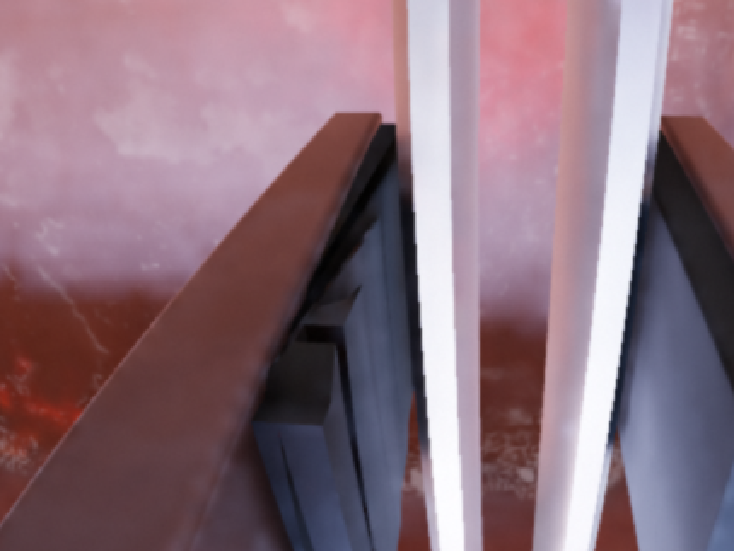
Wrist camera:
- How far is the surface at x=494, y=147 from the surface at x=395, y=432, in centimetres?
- Around 9.3 centimetres, point to point.
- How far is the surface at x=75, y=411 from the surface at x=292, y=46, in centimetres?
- Around 11.6 centimetres, point to point.
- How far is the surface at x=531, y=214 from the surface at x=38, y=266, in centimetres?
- Around 11.3 centimetres, point to point.
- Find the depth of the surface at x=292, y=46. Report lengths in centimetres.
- Roughly 12.7 centimetres from the viewpoint.
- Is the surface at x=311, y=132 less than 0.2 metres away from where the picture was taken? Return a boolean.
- true
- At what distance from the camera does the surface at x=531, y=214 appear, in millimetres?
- I'd estimate 144 millimetres.
